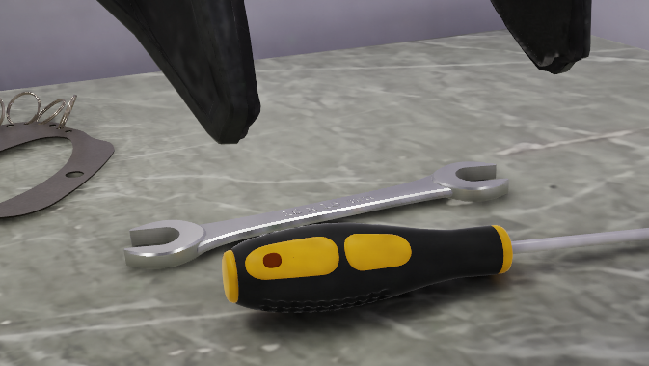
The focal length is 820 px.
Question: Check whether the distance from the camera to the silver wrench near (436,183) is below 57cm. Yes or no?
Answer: Yes.

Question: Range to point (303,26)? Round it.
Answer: 69cm.

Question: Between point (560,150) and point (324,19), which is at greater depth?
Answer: Point (324,19).

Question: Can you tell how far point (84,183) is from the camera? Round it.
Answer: 41cm.

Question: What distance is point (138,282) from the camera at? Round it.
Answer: 31cm.

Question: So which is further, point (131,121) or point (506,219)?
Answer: Point (131,121).

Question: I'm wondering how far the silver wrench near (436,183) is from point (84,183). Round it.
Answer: 17cm.

